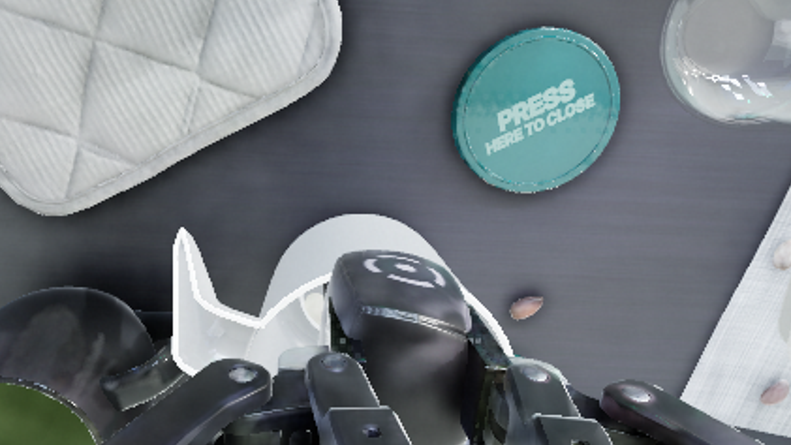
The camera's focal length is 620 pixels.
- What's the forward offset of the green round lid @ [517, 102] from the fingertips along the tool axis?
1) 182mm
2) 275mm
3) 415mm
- 1)
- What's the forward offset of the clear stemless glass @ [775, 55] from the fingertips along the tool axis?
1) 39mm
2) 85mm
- 2)
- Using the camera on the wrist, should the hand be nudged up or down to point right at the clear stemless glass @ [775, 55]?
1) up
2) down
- 1)
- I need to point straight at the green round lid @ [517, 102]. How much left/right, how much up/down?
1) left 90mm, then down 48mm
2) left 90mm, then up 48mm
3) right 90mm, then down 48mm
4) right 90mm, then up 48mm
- 4)
